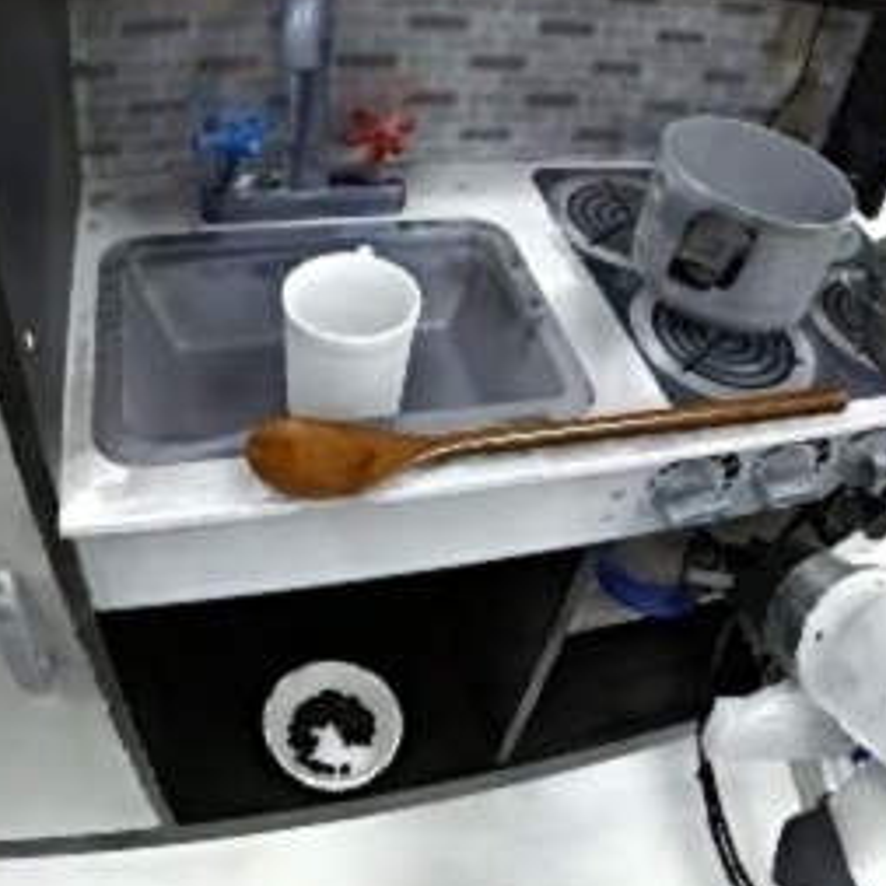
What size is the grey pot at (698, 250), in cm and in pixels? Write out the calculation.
Real size: about 11.6 cm
Edges: (648, 191), (829, 264)
Size in pixels = sqrt((829 - 648)^2 + (264 - 191)^2) = 195 px
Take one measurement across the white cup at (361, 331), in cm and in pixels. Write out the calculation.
Real size: about 6.3 cm
Edges: (287, 336), (412, 329)
Size in pixels = sqrt((412 - 287)^2 + (336 - 329)^2) = 125 px
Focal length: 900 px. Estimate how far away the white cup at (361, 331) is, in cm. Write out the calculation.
Distance = focal length * real size / size in pixels = 900 * 6.3 / 125 = 45.4 cm
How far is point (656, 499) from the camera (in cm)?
49.9
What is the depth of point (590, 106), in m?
0.626
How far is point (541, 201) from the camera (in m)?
0.605
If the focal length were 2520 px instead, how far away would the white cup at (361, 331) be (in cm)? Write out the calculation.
Distance = focal length * real size / size in pixels = 2520 * 6.3 / 125 = 127.0 cm
